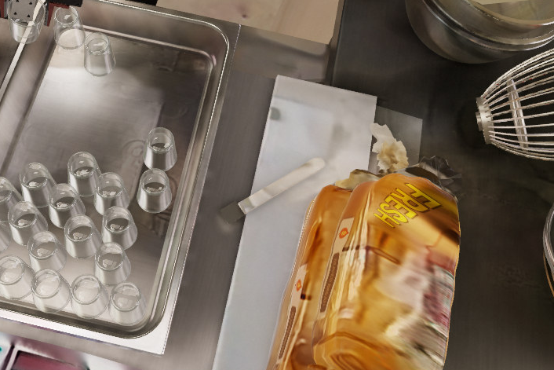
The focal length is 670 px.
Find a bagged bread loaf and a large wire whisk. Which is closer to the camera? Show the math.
Bagged bread loaf: pixel (379, 319), depth: about 76.1 cm
Large wire whisk: pixel (486, 122), depth: about 108.9 cm
Comparison: 76.1 < 108.9
Closer to the camera: bagged bread loaf
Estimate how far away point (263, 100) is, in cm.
113.1
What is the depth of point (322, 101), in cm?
113.3
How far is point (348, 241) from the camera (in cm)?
83.5
